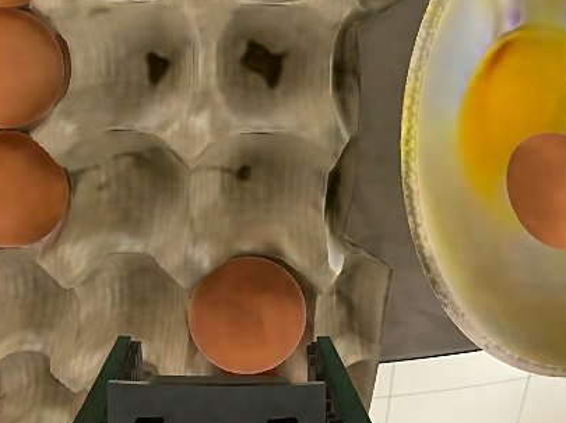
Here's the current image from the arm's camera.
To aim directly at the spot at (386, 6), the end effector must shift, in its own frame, up.
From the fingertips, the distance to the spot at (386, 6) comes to 144mm.
